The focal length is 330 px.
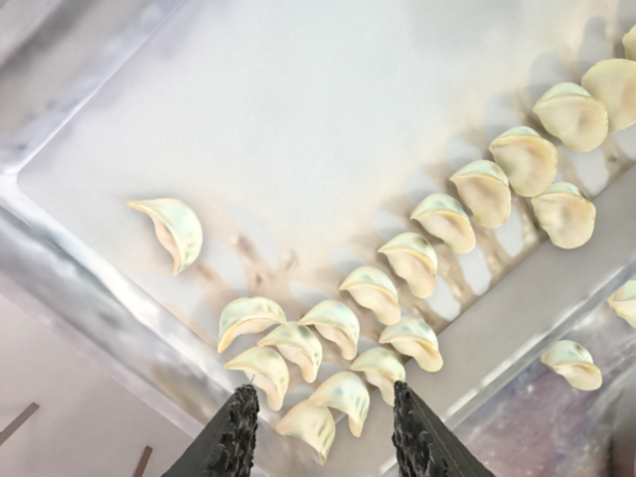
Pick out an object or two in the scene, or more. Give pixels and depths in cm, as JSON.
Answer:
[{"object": "dumpling", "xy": [168, 221], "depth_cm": 19.5}]

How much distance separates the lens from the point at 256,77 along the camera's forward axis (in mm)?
210

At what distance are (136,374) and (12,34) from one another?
7.41 inches

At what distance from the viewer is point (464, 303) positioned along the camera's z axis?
0.262 meters

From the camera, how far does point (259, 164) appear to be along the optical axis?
222 mm

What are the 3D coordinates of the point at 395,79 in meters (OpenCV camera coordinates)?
(0.052, -0.107, 0.220)

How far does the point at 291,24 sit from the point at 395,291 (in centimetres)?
19.0

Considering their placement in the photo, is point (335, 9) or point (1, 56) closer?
point (1, 56)

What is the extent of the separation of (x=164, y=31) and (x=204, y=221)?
118 mm

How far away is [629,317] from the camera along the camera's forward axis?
275 millimetres

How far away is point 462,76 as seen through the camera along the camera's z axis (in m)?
0.224

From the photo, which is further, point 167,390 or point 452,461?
point 167,390

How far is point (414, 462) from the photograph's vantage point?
79 mm

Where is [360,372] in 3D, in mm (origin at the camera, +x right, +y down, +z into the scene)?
(34, 108, 265)

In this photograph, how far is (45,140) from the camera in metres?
0.201

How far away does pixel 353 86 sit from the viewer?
218 mm

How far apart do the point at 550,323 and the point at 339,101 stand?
21.0 centimetres

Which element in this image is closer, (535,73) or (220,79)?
(220,79)
